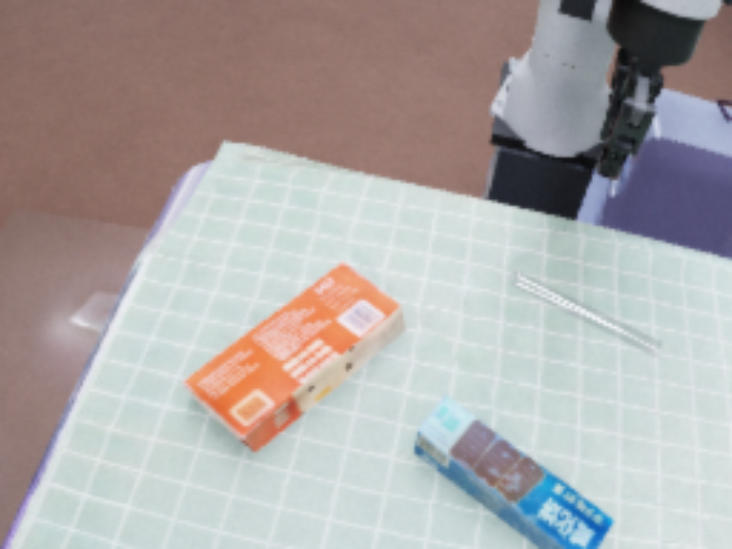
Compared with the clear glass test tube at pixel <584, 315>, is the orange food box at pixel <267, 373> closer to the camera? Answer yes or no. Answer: Yes.
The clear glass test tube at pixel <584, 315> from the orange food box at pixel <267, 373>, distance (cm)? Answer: About 36.5 cm.
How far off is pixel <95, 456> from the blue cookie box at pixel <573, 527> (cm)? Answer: About 46.3 cm.
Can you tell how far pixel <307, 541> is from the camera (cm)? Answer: About 58.9 cm.
